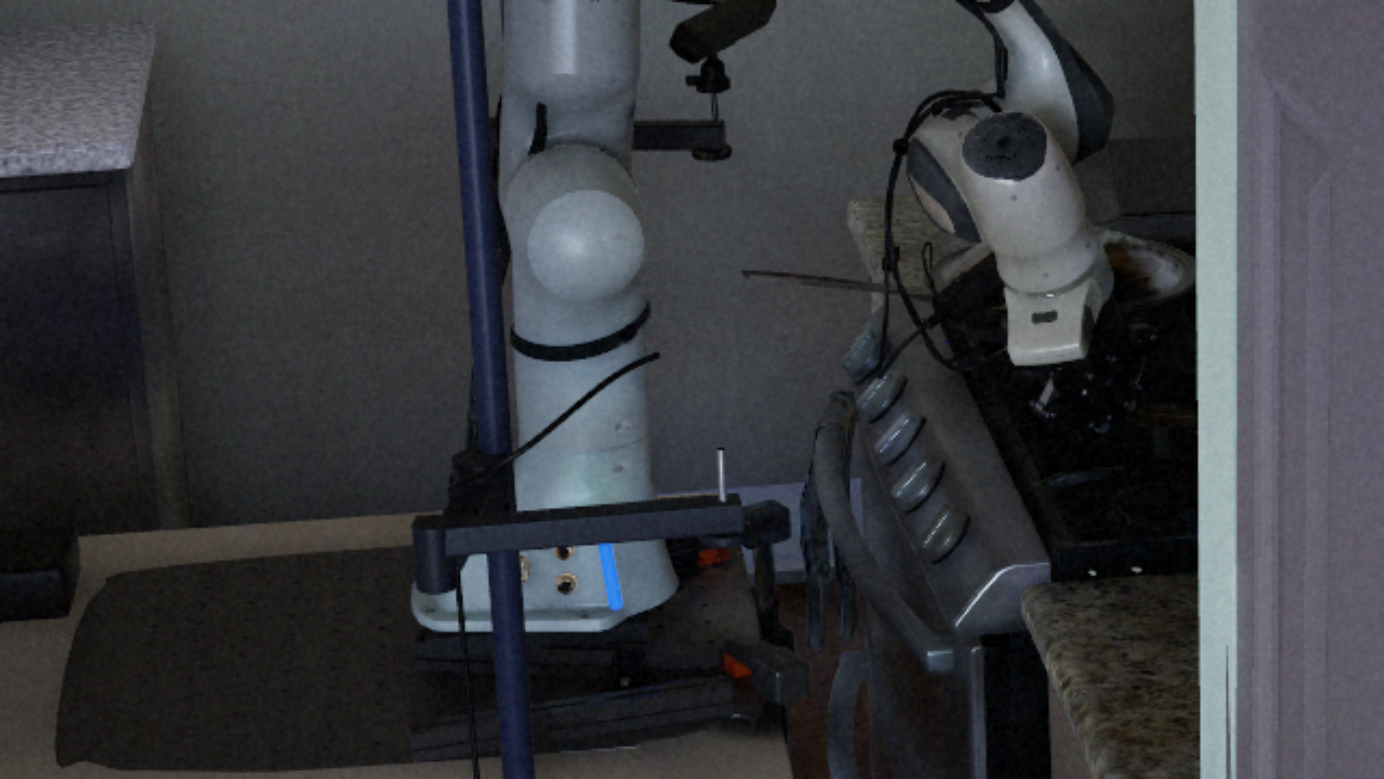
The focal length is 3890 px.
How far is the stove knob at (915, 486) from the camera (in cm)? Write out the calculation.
Physical size ≈ 5.6 cm
Endpoints: (899, 506), (940, 458)
Apparent size = √((940 - 899)² + (506 - 458)²) = 63 px
Distance from the camera = focal length · physical size / apparent size = 3890 · 5.6 / 63 = 345.8 cm
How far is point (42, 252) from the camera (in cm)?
481.3
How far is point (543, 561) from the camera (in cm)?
320.0
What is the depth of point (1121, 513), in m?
3.31
